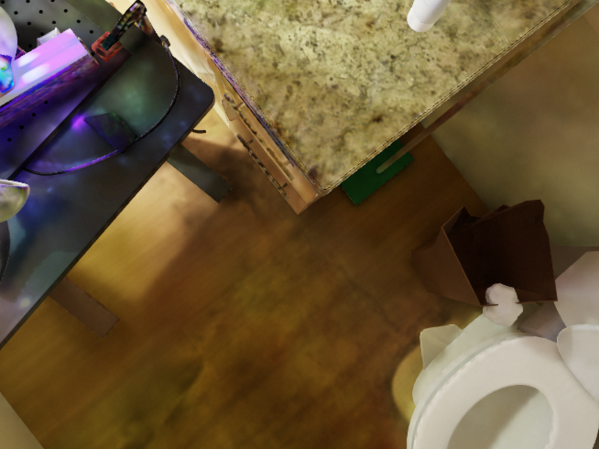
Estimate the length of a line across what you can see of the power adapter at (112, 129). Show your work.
True span ~ 6.6 cm
Edges: (96, 115), (130, 144)
Span in the image = sqrt((130 - 96)**2 + (144 - 115)**2) = 45 px
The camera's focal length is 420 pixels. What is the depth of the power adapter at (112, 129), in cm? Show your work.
Distance from the camera = focal length * true span / span in the image = 420 * 6.6 / 45 = 61.6 cm
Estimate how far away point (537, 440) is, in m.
1.123
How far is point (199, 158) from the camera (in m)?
1.373
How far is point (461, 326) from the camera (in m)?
1.410
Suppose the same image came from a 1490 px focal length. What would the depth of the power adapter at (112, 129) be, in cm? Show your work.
Distance from the camera = focal length * true span / span in the image = 1490 * 6.6 / 45 = 218.5 cm
